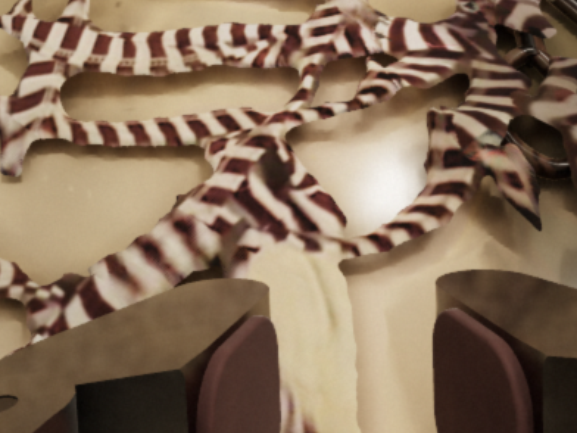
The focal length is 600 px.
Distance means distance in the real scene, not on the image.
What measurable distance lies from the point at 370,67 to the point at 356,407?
0.419ft

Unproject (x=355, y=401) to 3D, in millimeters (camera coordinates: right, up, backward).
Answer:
(20, -55, -182)

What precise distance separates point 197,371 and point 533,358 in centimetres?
4.7

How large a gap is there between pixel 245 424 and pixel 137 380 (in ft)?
0.079

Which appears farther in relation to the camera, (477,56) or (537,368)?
(477,56)

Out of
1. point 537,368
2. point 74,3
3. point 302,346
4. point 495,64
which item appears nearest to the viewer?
point 537,368

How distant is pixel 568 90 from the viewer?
0.744 feet

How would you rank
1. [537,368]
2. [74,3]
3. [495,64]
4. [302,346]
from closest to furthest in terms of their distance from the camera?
1. [537,368]
2. [302,346]
3. [495,64]
4. [74,3]

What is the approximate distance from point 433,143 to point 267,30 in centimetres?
9.1

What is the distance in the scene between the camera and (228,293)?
118 millimetres

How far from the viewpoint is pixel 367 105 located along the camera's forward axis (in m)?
0.227

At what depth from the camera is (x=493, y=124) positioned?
213mm

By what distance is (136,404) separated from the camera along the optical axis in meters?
0.083

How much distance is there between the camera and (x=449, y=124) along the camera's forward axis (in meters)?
0.214

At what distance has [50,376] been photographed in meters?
0.081

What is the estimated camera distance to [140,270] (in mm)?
205

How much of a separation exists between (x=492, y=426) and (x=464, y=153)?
13.4 cm

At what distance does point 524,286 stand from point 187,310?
0.206ft

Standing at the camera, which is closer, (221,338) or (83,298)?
(221,338)

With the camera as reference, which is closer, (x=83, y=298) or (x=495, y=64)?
(x=83, y=298)

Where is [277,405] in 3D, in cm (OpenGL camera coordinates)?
(-0.2, -3.5, -11.6)

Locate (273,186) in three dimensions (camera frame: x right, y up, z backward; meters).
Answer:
(-0.005, 0.011, -0.217)

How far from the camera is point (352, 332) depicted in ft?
0.638
